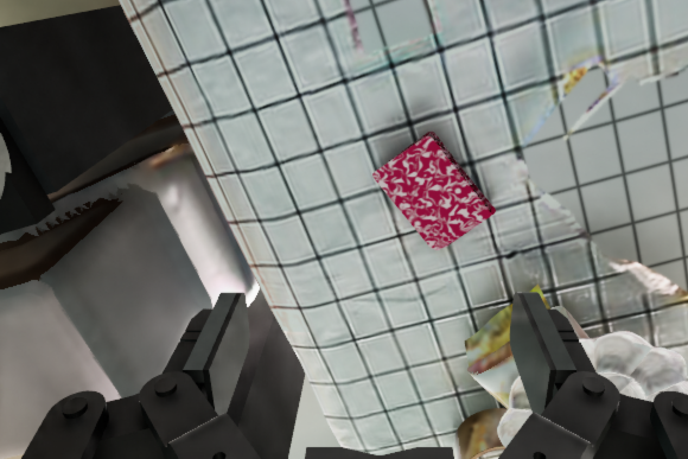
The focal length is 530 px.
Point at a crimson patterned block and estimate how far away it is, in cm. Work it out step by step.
Position in the image: (418, 192)
Endpoints: (404, 216), (461, 171)
Size in pixels = √((461 − 404)² + (216 − 171)²) = 73 px
True size ≈ 6.0 cm
Distance = focal length × true size / size in pixels = 530 × 6.0 / 73 = 43.6 cm
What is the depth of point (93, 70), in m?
0.557
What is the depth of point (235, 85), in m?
0.418
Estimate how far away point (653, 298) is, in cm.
48.6
